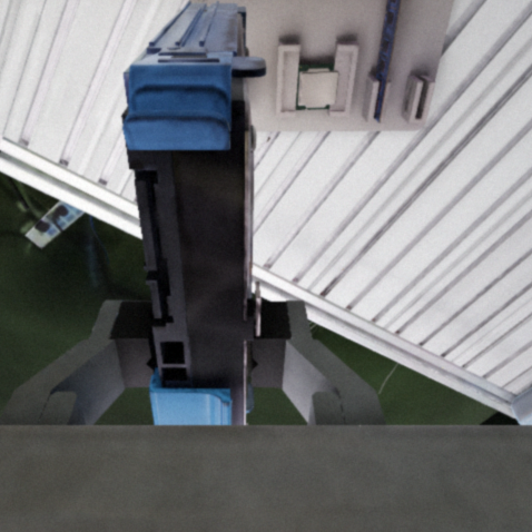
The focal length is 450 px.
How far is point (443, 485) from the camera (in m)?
0.070
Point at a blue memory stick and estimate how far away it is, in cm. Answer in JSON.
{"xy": [385, 59], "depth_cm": 36.5}
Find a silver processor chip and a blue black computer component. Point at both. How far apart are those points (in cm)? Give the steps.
Silver processor chip: at (313, 94), depth ≈ 38.9 cm
Blue black computer component: at (205, 144), depth ≈ 7.2 cm
Offset in the image plane ≈ 14.5 cm
Depth offset = 38.9 - 7.2 = 31.7 cm
Distance = √(offset in the image plane² + depth offset²) = √(14.5² + 31.7²) = 34.9 cm
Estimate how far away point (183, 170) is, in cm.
8.3
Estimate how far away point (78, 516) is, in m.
0.067
